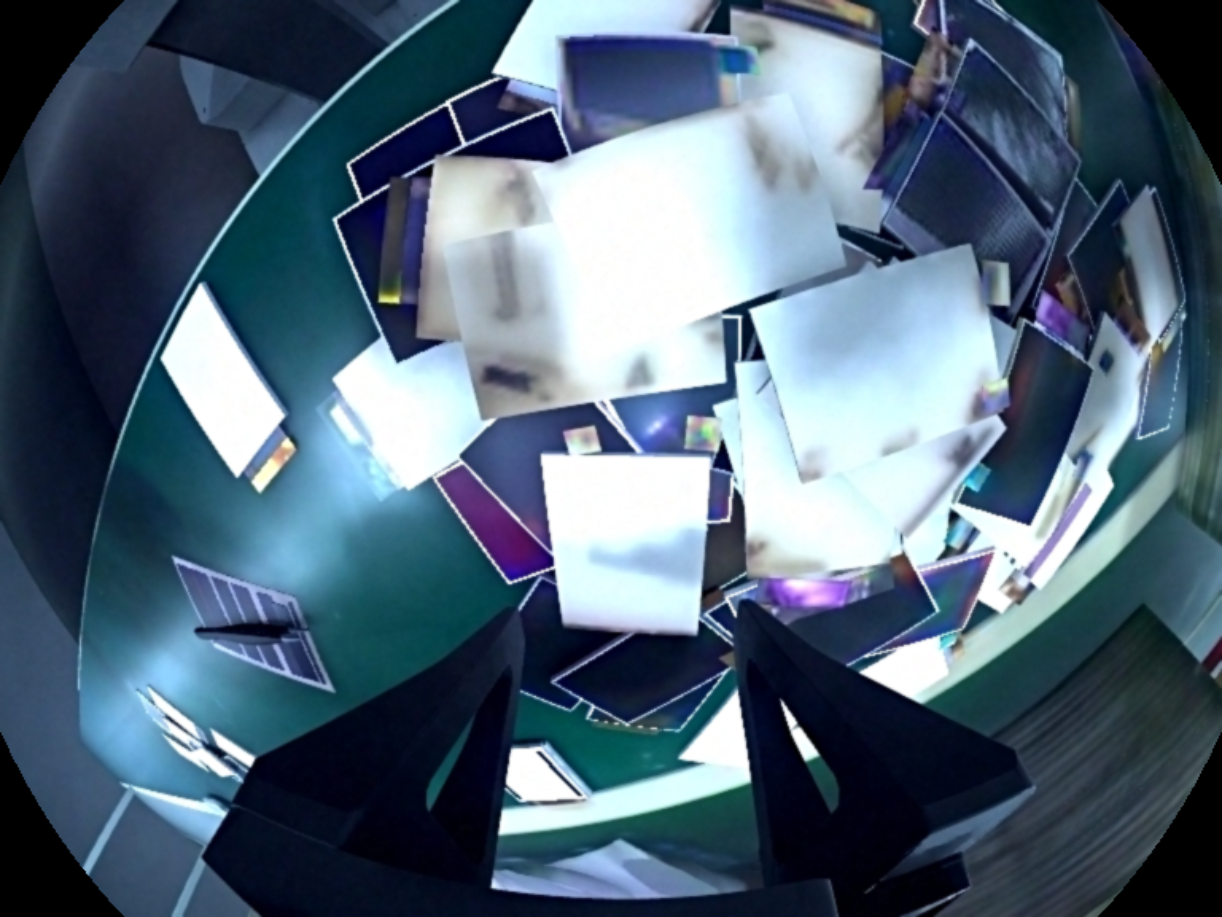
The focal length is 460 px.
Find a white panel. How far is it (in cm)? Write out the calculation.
Pixel: (618, 516)
Opposite edges: (549, 525), (706, 535)
Size in the image = sqrt((706 - 549)**2 + (535 - 525)**2) = 157 px
True size ~ 4.4 cm
Distance from the camera = focal length * true size / size in the image = 460 * 4.4 / 157 = 12.9 cm
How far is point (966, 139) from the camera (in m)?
0.08
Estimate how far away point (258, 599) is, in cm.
16.9
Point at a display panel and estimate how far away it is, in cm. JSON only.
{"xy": [1120, 371], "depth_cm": 9.5}
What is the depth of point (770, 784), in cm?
7.5
